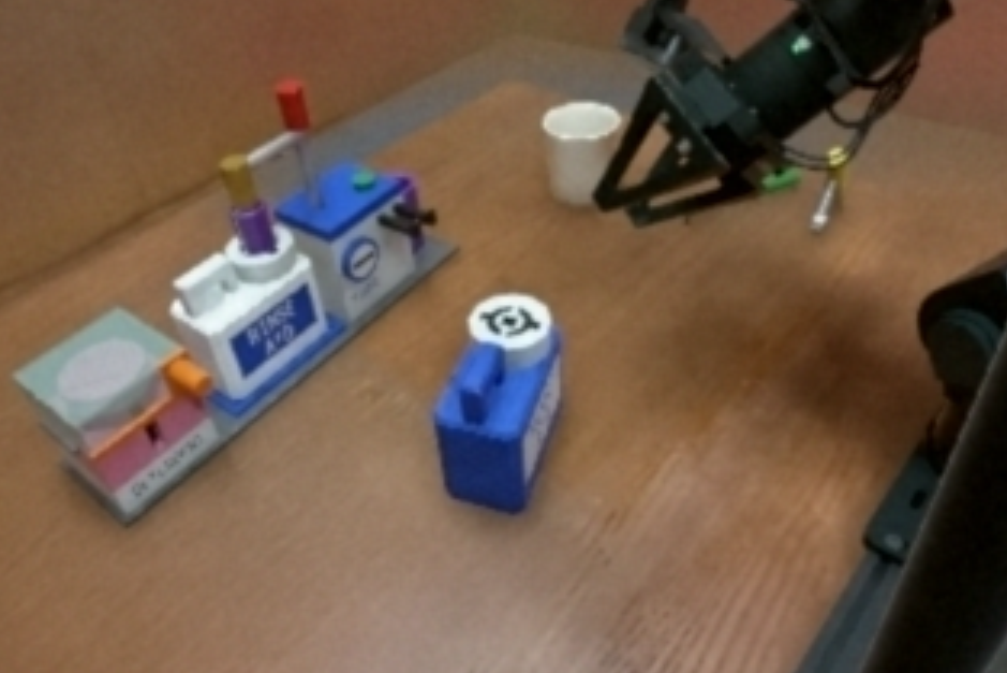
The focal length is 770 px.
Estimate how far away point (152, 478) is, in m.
0.555
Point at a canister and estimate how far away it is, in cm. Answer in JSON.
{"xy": [526, 397], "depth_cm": 48.8}
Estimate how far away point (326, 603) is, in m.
0.481
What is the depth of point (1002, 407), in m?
0.150
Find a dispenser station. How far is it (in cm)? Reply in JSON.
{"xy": [336, 217], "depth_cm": 64.0}
